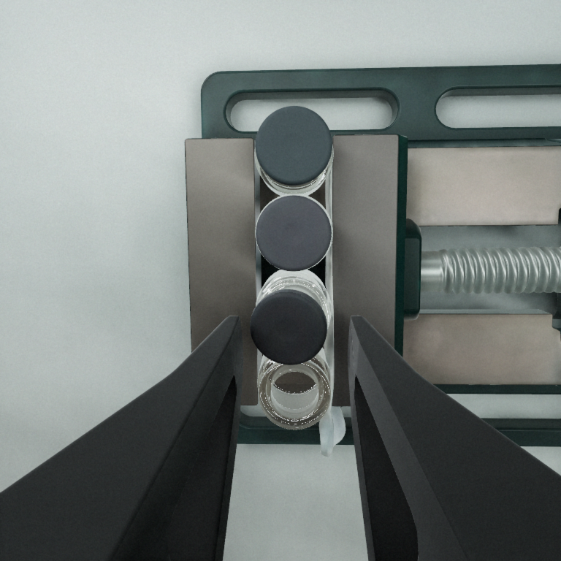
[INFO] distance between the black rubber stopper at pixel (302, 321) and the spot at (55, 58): 13.9cm
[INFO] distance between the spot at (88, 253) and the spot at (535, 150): 15.8cm
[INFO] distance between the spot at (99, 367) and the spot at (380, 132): 13.7cm
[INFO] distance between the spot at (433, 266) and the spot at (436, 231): 4.1cm
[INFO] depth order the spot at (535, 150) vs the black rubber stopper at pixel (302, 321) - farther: The spot at (535, 150)
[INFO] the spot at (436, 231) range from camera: 17.4cm
